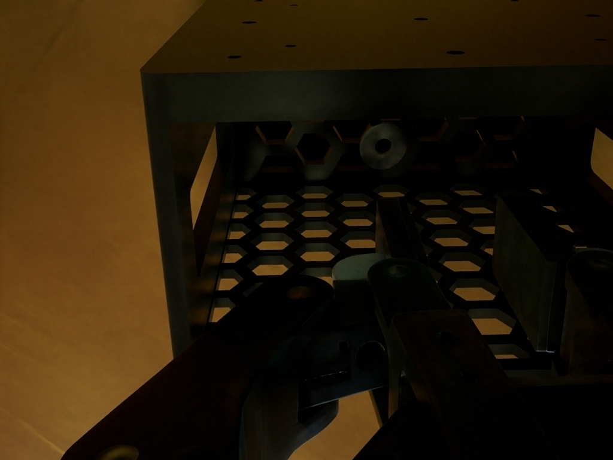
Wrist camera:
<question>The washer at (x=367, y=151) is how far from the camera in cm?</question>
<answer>About 28.2 cm.</answer>
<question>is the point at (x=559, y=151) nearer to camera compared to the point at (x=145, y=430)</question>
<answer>No.</answer>
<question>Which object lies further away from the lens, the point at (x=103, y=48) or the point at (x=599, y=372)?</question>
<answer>The point at (x=103, y=48).</answer>
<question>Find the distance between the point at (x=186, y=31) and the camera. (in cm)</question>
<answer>About 18.9 cm.</answer>
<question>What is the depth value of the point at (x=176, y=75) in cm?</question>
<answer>About 14.2 cm.</answer>
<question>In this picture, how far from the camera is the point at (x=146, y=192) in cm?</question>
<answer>About 29.9 cm.</answer>
